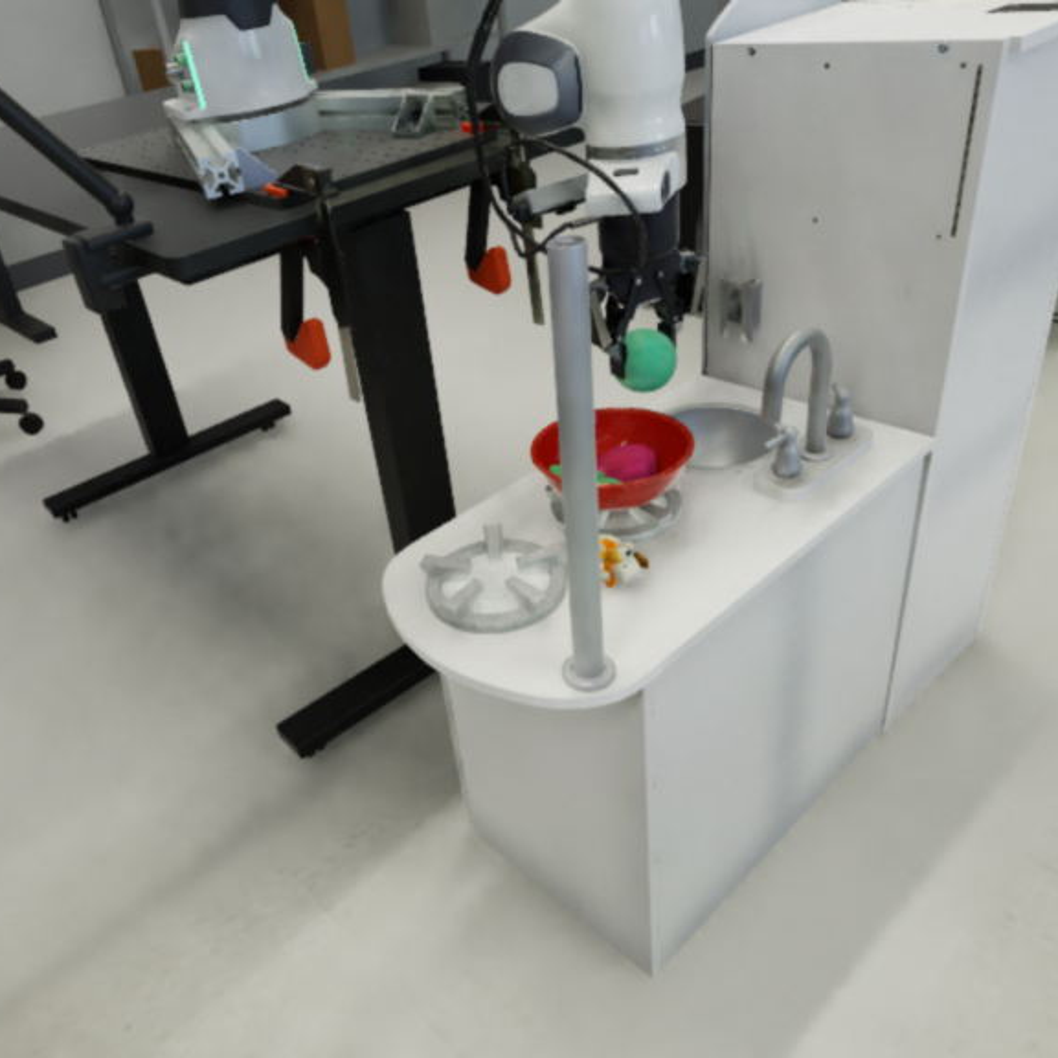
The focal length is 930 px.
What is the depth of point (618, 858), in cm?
92.9
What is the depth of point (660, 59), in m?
0.762
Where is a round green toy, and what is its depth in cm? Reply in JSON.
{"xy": [647, 351], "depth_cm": 91.5}
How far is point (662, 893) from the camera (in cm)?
93.2
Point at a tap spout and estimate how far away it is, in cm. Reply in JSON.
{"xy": [818, 377], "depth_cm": 91.2}
